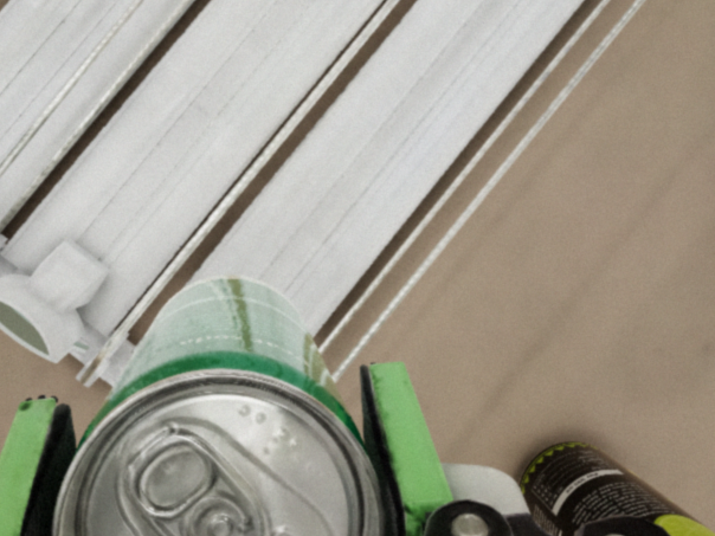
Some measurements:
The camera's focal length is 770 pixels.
the green can located at column 263, row 456 camera distance = 12.3 centimeters
distance camera to the spot at pixel column 141, row 247 = 37.2 centimeters
the spot at pixel column 432, row 476 distance from lens = 12.2 centimeters
closer one (the spot at pixel column 491, row 129, the spot at pixel column 120, row 21) = the spot at pixel column 120, row 21
the spot at pixel column 548, row 140 depth from viewpoint = 40.6 centimeters
